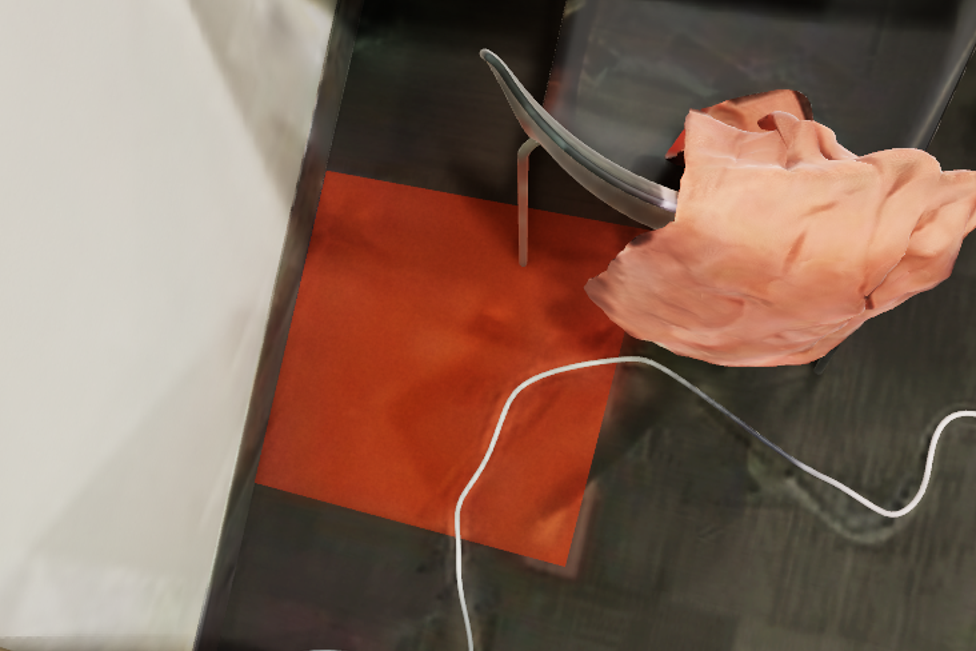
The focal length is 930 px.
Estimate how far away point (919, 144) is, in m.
1.048
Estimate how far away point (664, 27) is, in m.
1.129
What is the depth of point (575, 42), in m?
1.135
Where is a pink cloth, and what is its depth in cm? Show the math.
Location: (728, 283)
Edges: (681, 178), (894, 306)
Size in pixels = √((894 − 681)² + (306 − 178)²) = 249 px
Real size ≈ 21.9 cm
Depth = focal length × real size ÷ size in pixels = 930 × 21.9 ÷ 249 = 81.8 cm
